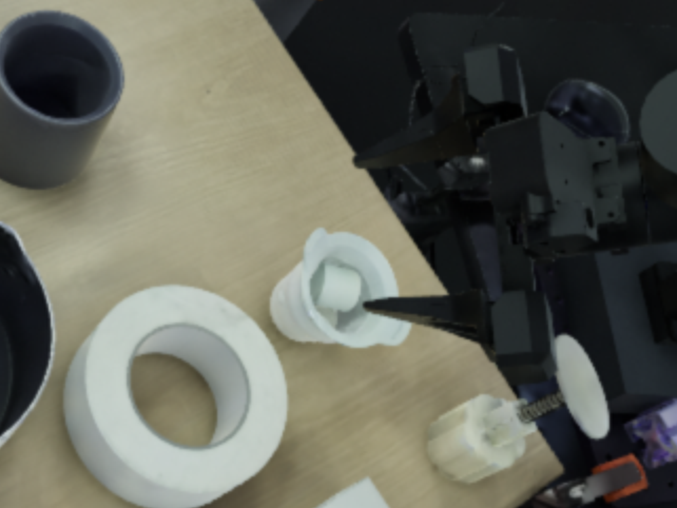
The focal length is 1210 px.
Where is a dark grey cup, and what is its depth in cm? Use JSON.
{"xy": [66, 95], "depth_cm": 84.4}
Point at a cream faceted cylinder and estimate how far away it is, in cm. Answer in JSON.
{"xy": [479, 422], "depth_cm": 81.4}
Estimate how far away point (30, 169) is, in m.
0.795
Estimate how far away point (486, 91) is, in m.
0.674
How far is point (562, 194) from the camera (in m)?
0.602
